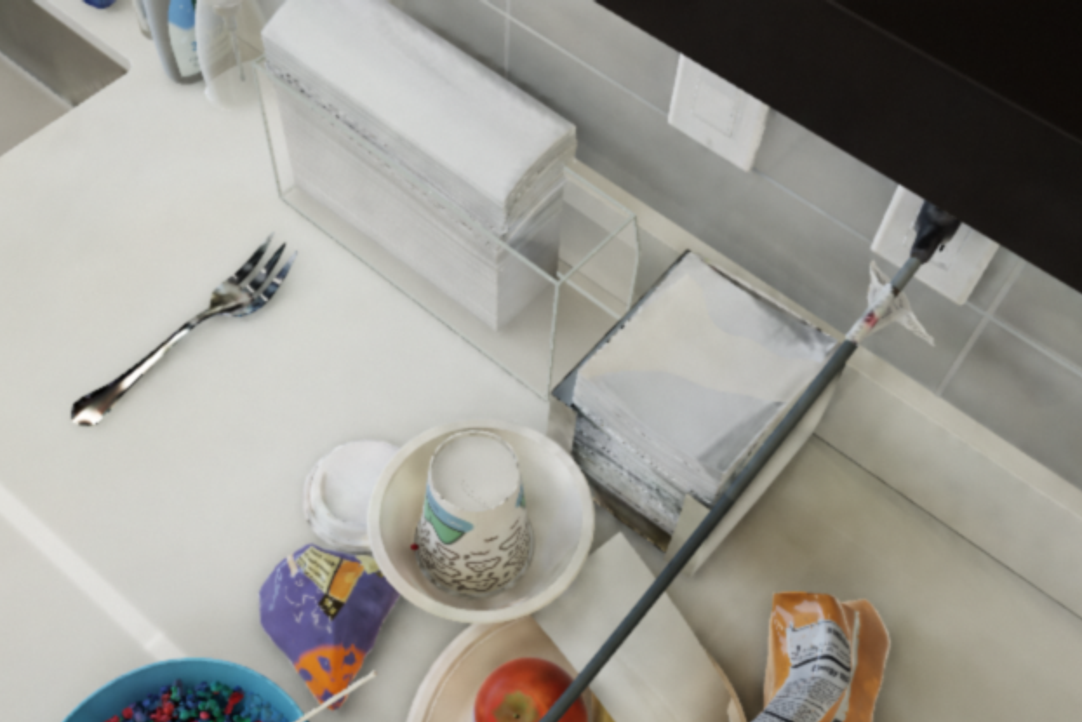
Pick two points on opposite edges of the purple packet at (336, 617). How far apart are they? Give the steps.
Physical span: about 8.8 cm
Edge pixels: (289, 555), (365, 655)
Apparent span = sqrt((365 - 289)^2 + (655 - 555)^2) = 126 px
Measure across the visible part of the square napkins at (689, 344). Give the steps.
Physical span: about 12.1 cm
Edge pixels: (640, 306), (779, 415)
Apparent span = sqrt((779 - 640)^2 + (415 - 306)^2) = 177 px
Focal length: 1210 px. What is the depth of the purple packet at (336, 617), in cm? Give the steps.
Distance = focal length * physical span / apparent span = 1210 * 8.8 / 126 = 84.5 cm
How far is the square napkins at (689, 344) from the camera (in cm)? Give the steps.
Distance = focal length * physical span / apparent span = 1210 * 12.1 / 177 = 82.7 cm
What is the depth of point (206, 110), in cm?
109.8
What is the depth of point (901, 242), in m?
0.77
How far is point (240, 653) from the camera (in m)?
0.83
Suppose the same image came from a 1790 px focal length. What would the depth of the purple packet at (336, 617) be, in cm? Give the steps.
Distance = focal length * physical span / apparent span = 1790 * 8.8 / 126 = 125.0 cm
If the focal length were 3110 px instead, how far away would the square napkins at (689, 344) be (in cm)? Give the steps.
Distance = focal length * physical span / apparent span = 3110 * 12.1 / 177 = 212.6 cm
